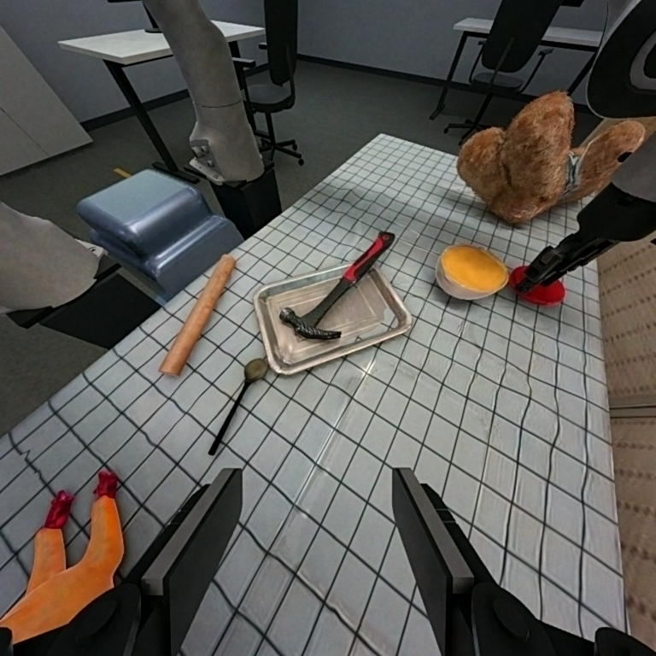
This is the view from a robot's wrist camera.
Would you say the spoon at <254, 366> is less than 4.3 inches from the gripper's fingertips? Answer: No.
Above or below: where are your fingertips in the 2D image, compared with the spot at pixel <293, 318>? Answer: Below.
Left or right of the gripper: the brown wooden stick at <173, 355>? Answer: Left.
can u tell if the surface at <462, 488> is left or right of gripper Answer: Right.
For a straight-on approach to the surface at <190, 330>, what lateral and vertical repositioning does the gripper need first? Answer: 8.5 inches to the left, 2.3 inches up.
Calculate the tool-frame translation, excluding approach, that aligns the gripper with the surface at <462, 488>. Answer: 6.8 inches to the right, 5.3 inches down.
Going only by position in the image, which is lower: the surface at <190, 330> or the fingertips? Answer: The fingertips.
